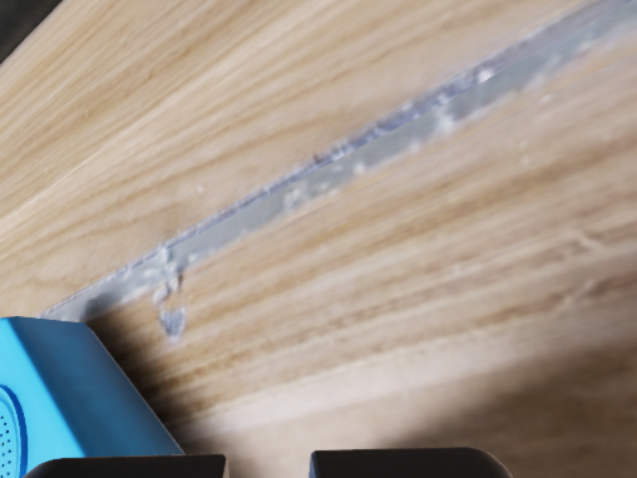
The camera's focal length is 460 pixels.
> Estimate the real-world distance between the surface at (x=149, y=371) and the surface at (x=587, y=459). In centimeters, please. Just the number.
17.2
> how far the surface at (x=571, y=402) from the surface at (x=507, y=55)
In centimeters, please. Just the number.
10.9
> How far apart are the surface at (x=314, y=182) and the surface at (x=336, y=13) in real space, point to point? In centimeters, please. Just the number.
7.8
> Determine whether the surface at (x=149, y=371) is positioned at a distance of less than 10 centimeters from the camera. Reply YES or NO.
NO
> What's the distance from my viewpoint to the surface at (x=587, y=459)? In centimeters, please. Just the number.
12.1
